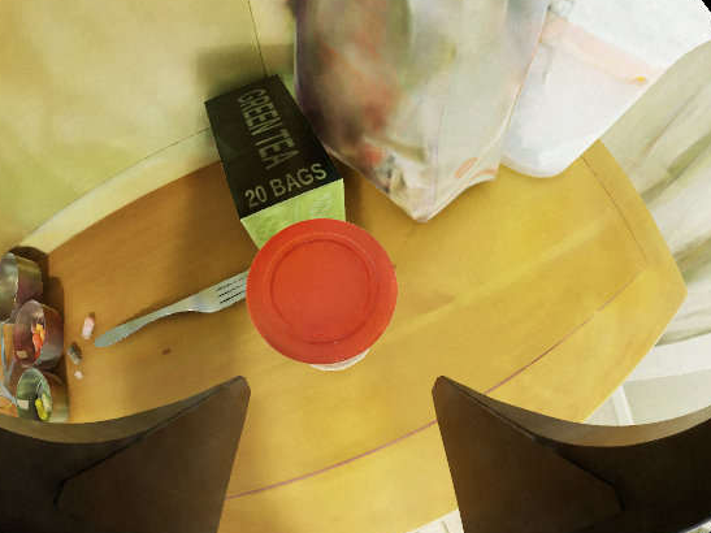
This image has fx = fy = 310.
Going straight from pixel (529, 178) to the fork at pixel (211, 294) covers 0.34 m.
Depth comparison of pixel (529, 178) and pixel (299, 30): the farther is pixel (529, 178).
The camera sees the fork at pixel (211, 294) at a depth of 0.24 m.
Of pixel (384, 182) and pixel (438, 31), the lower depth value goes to pixel (438, 31).
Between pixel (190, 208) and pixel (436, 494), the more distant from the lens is pixel (190, 208).
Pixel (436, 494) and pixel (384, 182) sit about 0.24 m from each other.
